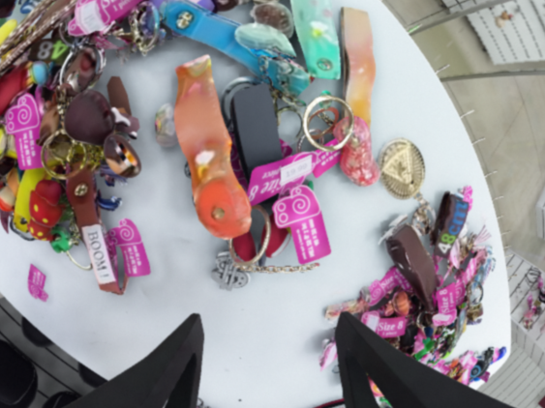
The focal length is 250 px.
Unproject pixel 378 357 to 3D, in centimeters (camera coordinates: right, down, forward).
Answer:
(2.9, 4.1, 5.6)

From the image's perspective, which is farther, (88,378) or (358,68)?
(88,378)

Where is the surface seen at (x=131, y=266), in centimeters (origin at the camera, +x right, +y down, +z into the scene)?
(-10.7, 4.7, 16.9)

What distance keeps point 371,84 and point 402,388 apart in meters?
0.161

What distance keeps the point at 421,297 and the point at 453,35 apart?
108.9 cm

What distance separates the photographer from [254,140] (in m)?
0.128

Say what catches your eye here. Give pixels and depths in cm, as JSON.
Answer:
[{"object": "orange strap keychain", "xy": [209, 141], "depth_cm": 11.9}, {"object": "mint green strap keychain", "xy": [318, 5], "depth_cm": 11.3}]

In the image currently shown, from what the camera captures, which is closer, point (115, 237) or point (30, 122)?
point (30, 122)

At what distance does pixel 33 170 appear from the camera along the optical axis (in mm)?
112

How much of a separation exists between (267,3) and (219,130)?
0.091 m

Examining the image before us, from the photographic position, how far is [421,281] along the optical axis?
17.2 cm

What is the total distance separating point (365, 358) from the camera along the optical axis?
0.206 ft

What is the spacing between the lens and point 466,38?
63.6 centimetres

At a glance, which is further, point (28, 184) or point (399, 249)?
point (399, 249)

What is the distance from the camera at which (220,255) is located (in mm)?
171

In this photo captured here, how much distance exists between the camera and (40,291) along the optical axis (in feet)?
0.547

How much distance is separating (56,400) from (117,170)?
119.1 cm

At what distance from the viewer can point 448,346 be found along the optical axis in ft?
0.572
